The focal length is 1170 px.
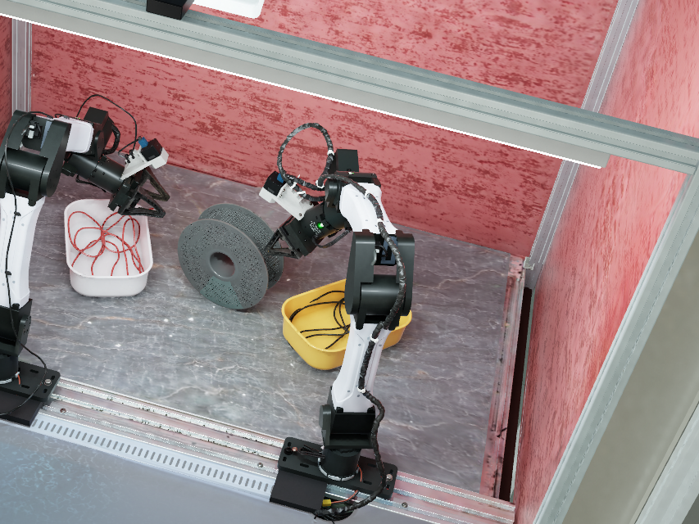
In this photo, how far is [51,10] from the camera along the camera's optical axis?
4.177ft

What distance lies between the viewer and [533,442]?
2033mm

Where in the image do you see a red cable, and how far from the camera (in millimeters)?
(105, 231), 2361 millimeters

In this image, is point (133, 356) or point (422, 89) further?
point (133, 356)

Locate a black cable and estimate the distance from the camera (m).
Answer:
[321,329], 2.268 m

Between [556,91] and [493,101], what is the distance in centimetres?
116.3

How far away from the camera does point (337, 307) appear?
2.326 meters

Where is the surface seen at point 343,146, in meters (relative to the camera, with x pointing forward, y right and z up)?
(2.522, -0.012, 0.251)

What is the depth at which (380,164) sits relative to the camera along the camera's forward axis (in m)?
2.532

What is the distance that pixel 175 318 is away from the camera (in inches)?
87.65

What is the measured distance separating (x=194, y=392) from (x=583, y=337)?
70.4cm

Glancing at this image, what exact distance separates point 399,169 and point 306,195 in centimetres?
53.5

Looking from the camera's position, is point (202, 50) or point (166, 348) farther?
point (166, 348)

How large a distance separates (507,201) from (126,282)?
0.848 m

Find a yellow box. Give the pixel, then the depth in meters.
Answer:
(317,355), 2.154 meters

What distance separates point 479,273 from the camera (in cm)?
250.7

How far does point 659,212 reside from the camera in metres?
1.466

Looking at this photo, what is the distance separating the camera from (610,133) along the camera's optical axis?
1.236 m

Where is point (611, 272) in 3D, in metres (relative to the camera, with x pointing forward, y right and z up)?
(1.726, 0.386, -0.015)

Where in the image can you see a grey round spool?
[232,231]

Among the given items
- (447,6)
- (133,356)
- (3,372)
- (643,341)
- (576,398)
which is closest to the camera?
(643,341)
